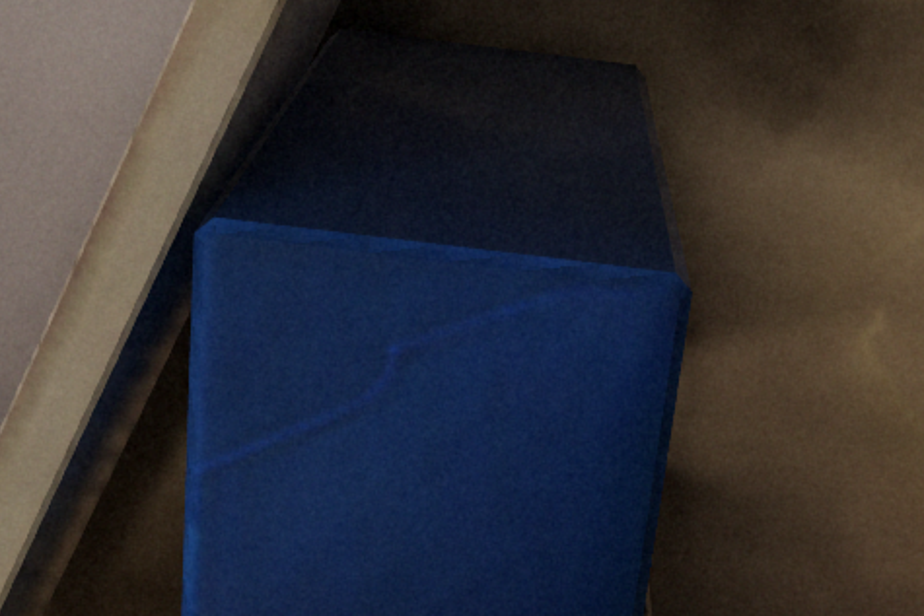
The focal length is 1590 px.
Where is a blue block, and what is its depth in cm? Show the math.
Location: (469, 321)
Edge pixels: (191, 329), (678, 385)
Span in the image = √((678 − 191)² + (385 − 329)²) = 490 px
Actual span ≈ 2.9 cm
Depth = focal length × actual span ÷ span in the image = 1590 × 2.9 ÷ 490 = 9.4 cm
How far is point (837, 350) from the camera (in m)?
0.16
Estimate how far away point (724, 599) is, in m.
0.17
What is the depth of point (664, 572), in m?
0.17
